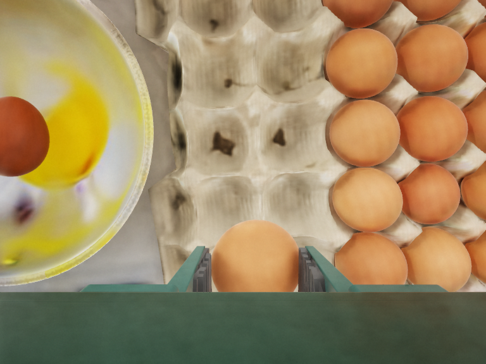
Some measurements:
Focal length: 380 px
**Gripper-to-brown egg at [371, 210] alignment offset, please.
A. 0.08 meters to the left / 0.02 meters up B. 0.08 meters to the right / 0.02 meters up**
B

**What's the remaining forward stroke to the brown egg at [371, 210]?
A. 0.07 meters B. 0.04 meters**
A

